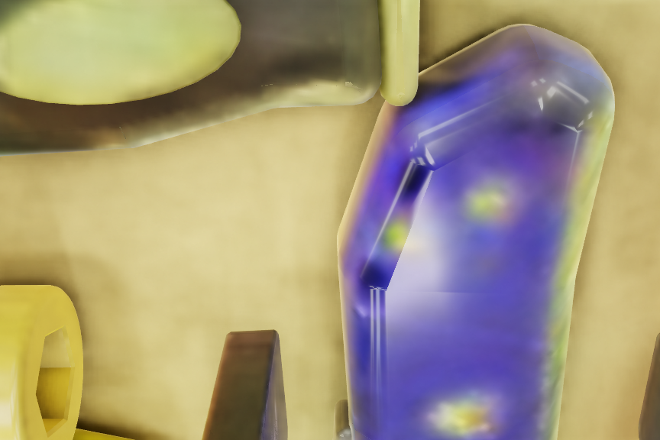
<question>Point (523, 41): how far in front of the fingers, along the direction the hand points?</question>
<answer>5 mm</answer>
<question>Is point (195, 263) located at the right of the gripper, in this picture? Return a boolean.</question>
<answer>False</answer>
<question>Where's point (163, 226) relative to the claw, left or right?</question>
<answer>Left</answer>
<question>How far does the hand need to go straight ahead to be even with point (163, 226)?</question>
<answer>13 mm</answer>
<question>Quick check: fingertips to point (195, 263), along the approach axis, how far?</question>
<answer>13 mm</answer>
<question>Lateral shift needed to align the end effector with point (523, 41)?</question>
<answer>6 mm right</answer>
